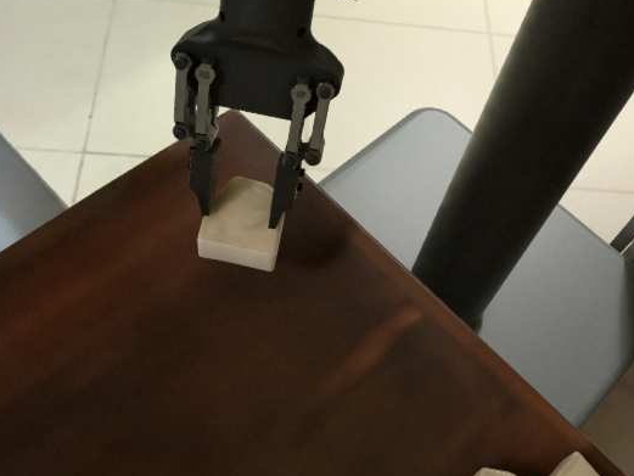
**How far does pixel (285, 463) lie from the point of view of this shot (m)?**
0.470 metres.

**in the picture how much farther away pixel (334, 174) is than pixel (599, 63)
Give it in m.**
0.632 metres.

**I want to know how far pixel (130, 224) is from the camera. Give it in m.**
0.540 metres.

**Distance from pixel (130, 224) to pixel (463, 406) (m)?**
0.251 metres.

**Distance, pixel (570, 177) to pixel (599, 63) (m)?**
0.191 metres.

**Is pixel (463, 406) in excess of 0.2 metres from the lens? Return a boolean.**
True

